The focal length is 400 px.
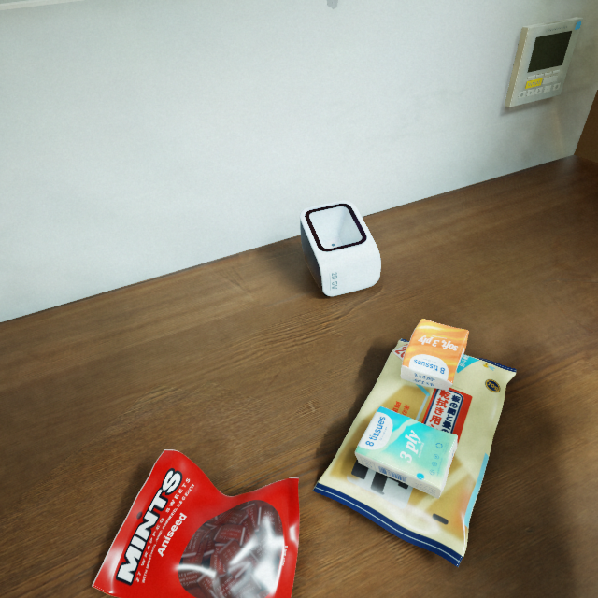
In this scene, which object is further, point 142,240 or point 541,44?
point 541,44

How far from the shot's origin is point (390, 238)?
68.3 centimetres

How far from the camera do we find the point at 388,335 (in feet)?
1.672

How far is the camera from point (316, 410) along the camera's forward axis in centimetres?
43.3

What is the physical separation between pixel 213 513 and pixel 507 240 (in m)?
0.583

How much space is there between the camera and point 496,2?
616 mm

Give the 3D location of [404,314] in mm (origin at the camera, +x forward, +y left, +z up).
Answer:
(538, -140, -21)

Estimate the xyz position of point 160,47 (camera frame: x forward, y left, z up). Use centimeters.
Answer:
(48.2, 16.6, 30.2)

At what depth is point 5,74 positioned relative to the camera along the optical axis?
1.449 feet

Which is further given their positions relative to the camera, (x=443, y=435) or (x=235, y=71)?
(x=235, y=71)

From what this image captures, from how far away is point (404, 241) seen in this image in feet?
2.209

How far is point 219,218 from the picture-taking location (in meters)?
0.638

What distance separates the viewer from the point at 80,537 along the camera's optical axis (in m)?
0.353

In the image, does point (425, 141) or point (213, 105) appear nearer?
point (213, 105)

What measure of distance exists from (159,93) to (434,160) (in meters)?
0.485

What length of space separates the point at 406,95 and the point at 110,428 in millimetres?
636

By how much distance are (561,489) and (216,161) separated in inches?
21.97
